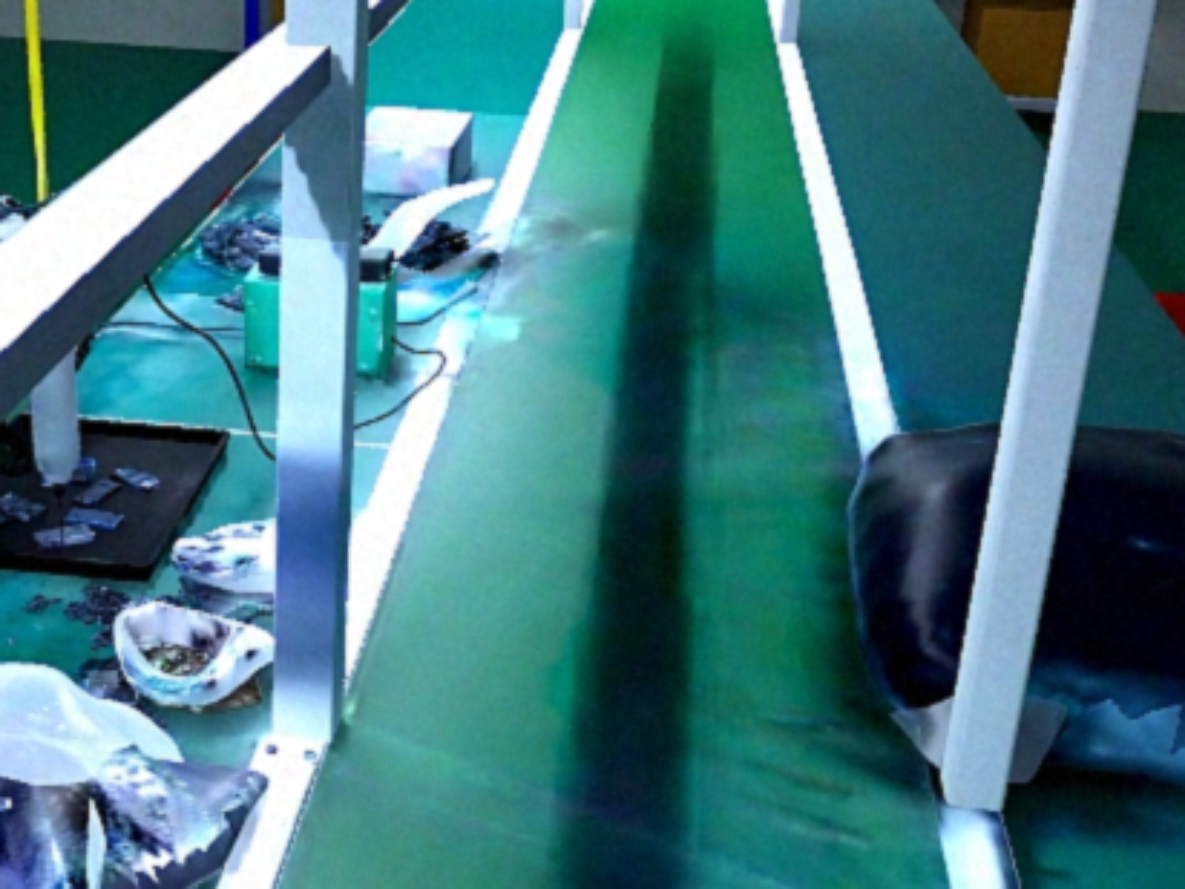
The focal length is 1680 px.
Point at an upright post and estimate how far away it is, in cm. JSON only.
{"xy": [312, 312], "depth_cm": 94.2}
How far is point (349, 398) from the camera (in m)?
0.978
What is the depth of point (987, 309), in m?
1.846
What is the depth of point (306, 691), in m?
1.036
